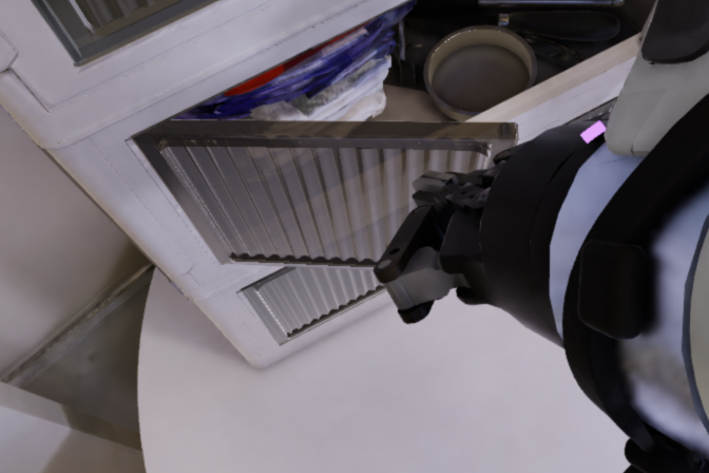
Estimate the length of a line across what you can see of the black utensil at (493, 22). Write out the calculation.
True size ≈ 18.0 cm
Endpoints: (406, 20), (619, 26)
Size in pixels = √((619 - 406)² + (26 - 20)²) = 213 px
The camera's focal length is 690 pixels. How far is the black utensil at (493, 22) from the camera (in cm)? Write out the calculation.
Depth = focal length · true size / size in pixels = 690 · 18.0 / 213 = 58.3 cm
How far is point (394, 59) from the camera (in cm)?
64.1
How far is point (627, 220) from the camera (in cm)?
14.4
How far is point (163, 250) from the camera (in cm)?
47.6
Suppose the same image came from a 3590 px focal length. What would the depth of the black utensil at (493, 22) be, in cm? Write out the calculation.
Depth = focal length · true size / size in pixels = 3590 · 18.0 / 213 = 303.4 cm
